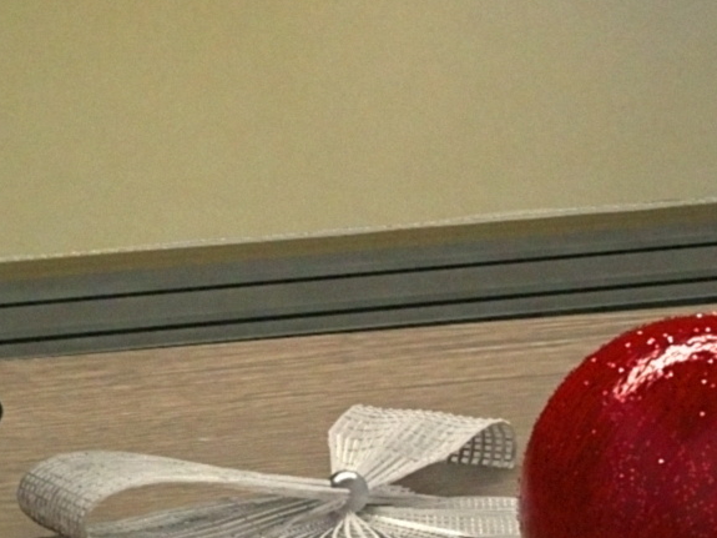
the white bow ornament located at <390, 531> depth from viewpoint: 0.68 meters.
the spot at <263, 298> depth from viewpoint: 0.85 meters.
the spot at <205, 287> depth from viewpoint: 0.87 meters.
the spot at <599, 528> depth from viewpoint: 0.58 meters.
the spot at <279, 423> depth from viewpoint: 0.75 meters.
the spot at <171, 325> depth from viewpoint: 0.83 meters.
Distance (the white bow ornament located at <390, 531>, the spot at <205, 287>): 0.19 meters.
